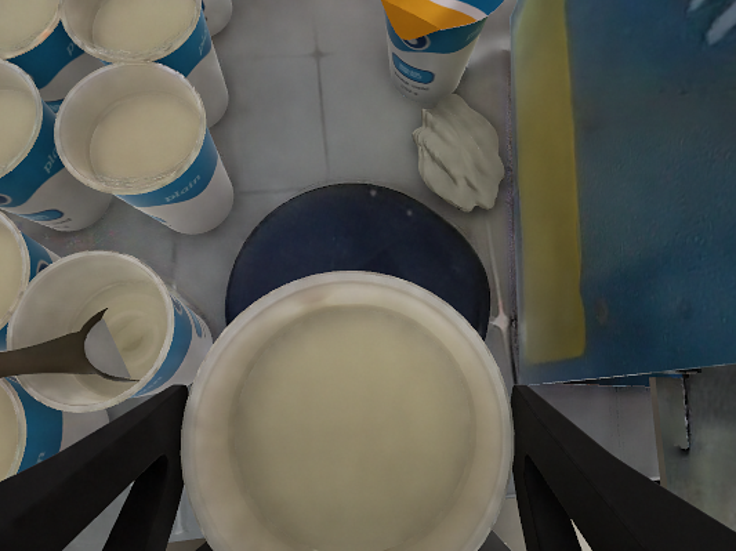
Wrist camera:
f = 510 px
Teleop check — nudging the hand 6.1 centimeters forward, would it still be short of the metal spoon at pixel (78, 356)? Yes
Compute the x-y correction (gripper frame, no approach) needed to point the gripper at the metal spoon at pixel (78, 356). 13.8 centimeters to the left, 6.9 centimeters down
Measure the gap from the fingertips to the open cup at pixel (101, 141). 22.7 centimeters
